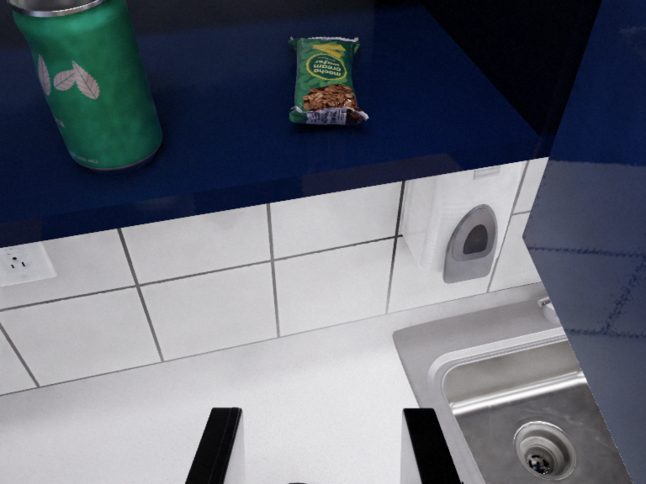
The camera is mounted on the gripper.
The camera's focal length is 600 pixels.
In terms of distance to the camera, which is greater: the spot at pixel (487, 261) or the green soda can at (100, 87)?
the spot at pixel (487, 261)

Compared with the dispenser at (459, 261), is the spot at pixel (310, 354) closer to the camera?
no

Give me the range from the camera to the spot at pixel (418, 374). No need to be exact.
100 cm

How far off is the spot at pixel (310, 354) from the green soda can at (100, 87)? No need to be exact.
78 cm

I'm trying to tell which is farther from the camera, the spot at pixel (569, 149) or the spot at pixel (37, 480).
the spot at pixel (37, 480)

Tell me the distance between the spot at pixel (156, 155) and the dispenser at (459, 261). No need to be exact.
58 cm

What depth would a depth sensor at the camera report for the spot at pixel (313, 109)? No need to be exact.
37 cm

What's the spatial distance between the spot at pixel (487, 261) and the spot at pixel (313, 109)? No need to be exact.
57 cm

